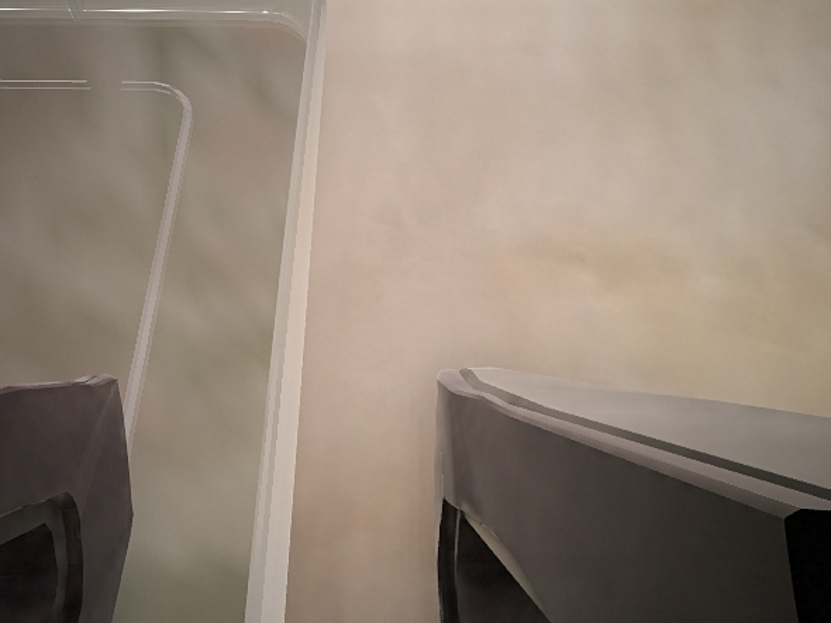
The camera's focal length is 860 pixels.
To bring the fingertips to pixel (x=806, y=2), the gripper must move 3.0 inches right, 1.5 inches up and 3.1 inches forward.
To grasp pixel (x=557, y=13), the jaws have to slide right.
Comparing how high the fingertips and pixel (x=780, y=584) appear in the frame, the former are higher.
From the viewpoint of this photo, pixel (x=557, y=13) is 5.3 inches away.
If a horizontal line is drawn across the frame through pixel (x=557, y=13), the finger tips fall below it.
